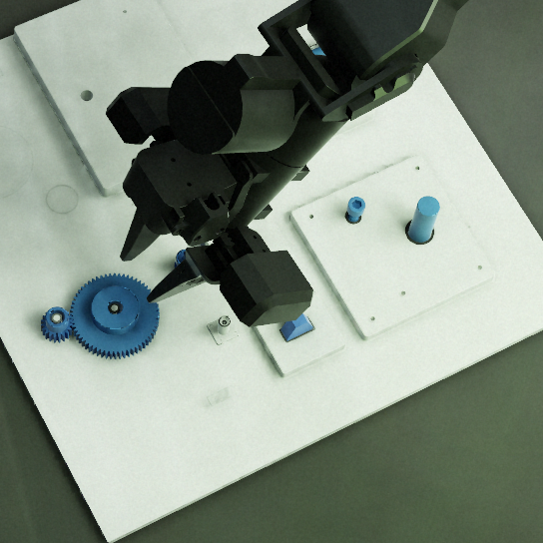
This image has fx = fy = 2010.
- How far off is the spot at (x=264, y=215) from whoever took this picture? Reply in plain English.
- Seen from the camera, the spot at (x=264, y=215) lies at a depth of 1.35 m.
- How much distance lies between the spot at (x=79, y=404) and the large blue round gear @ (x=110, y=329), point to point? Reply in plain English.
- The spot at (x=79, y=404) and the large blue round gear @ (x=110, y=329) are 0.06 m apart.
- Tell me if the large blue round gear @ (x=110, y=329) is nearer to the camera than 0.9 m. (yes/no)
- No
